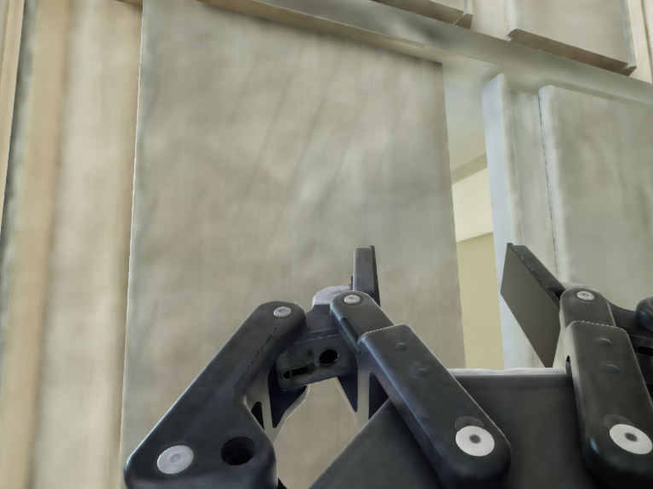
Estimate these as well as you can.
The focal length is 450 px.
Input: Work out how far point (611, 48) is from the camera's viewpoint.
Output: 30.5 centimeters.
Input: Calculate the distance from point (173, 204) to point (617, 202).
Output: 26.9 centimeters.
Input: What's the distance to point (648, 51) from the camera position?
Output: 34.2 centimeters.
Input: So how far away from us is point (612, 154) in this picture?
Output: 28.6 centimeters.
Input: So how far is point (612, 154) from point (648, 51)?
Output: 13.1 centimeters.
